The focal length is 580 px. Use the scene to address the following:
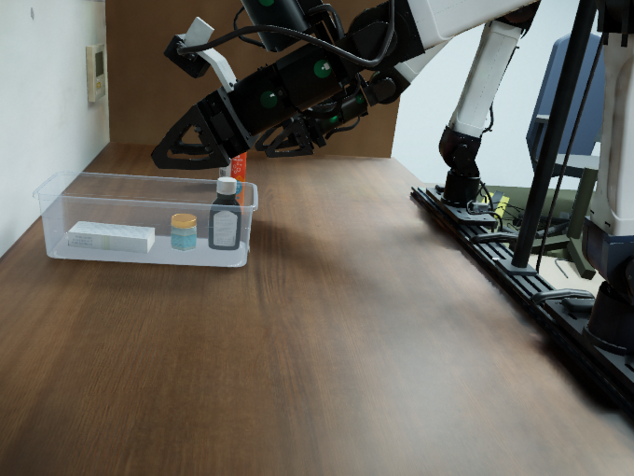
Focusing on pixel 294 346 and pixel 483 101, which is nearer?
pixel 294 346

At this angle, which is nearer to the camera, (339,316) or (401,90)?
(339,316)

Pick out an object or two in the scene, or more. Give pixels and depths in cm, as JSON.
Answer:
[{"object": "clear plastic container", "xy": [178, 207], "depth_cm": 80.1}, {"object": "thin black cable", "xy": [577, 119], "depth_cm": 81.2}]

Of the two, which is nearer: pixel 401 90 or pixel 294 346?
pixel 294 346

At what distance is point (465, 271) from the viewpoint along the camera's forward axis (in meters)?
0.94

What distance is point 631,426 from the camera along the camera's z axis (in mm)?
606

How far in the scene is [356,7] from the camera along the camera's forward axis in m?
1.50

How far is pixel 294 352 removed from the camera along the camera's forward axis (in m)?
0.66

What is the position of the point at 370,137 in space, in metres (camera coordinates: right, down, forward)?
(0.150, -0.285, 1.646)

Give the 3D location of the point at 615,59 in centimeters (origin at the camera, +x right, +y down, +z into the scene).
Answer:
(28.5, -17.1, 56.7)

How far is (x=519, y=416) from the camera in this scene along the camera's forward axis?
1.965 ft

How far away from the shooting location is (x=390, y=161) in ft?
5.37

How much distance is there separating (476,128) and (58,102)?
2.543 feet

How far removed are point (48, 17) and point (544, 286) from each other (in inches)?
36.37

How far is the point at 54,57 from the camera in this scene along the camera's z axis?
102.0 centimetres

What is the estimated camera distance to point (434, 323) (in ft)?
2.51

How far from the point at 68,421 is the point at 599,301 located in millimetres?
566

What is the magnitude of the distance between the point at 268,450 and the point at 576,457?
0.938 feet
